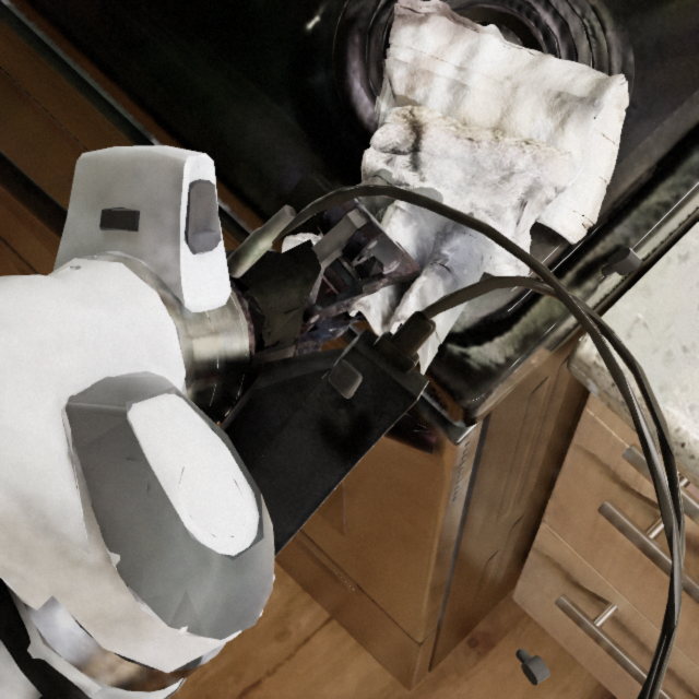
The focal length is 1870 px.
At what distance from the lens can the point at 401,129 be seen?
1.041 metres

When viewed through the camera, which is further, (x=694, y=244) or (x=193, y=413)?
(x=694, y=244)

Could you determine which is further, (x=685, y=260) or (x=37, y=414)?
(x=685, y=260)

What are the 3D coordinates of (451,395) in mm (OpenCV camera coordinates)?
(55, 25, 1002)

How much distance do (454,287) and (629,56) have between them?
19.6cm

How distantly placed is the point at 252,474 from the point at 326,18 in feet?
1.192

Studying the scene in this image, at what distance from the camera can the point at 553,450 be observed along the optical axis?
1.360 m

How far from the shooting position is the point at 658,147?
1.058m

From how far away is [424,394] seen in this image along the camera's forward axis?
104.0cm

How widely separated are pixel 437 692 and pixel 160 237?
1.145 m

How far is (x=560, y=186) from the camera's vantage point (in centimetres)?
102.0

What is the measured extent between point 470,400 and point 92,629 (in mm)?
348

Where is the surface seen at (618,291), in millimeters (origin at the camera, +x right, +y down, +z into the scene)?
(156, -34, 1082)

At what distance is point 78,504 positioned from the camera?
0.694 metres

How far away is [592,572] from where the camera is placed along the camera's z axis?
4.946ft

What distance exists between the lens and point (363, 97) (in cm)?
106.2

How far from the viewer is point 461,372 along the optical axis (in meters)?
1.002

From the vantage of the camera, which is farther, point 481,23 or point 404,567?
point 404,567

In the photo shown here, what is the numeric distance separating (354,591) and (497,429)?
1.922 feet

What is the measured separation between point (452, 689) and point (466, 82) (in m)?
0.958

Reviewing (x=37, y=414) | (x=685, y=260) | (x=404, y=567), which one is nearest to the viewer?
(x=37, y=414)

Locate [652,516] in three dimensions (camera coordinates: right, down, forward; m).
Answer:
(0.208, 0.115, 1.284)

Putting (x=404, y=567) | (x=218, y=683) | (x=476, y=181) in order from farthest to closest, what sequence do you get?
1. (x=218, y=683)
2. (x=404, y=567)
3. (x=476, y=181)
